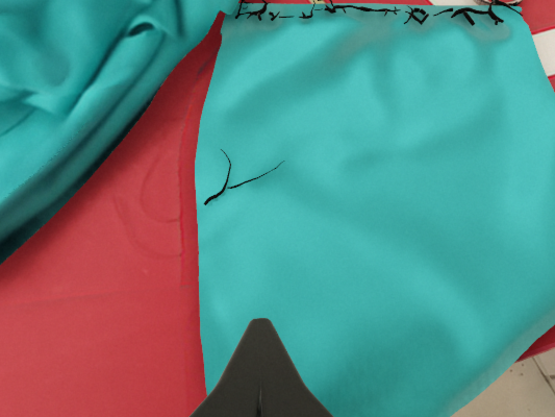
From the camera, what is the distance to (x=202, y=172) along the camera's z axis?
17.1 cm

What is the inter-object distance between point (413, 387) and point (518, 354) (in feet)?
0.122

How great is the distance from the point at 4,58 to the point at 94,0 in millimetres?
39

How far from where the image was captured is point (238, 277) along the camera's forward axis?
15.3 cm

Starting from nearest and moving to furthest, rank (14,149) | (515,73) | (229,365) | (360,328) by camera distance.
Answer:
(229,365) < (360,328) < (14,149) < (515,73)

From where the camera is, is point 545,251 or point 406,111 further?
point 406,111

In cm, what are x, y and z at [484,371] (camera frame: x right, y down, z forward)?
(6.4, 5.1, 13.7)

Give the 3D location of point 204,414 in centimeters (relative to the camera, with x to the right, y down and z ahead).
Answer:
(-1.1, 3.1, 6.3)

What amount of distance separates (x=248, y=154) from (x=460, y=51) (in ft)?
0.336

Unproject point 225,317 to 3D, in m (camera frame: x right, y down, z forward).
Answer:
(-0.017, 0.037, 0.146)

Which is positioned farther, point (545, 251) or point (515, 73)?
point (515, 73)

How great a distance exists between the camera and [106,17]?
169 millimetres

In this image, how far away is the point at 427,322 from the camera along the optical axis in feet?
0.474

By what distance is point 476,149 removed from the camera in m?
0.177

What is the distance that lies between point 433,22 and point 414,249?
0.107 m

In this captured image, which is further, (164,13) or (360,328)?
(164,13)

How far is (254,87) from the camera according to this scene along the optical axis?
18.7cm

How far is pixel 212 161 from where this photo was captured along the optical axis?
0.173 meters

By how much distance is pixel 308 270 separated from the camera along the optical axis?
155mm

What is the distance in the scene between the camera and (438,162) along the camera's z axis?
0.175 m

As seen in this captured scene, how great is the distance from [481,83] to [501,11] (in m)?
0.040

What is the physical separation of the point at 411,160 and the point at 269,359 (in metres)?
0.118

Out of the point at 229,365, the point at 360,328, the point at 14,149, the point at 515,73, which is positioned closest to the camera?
the point at 229,365
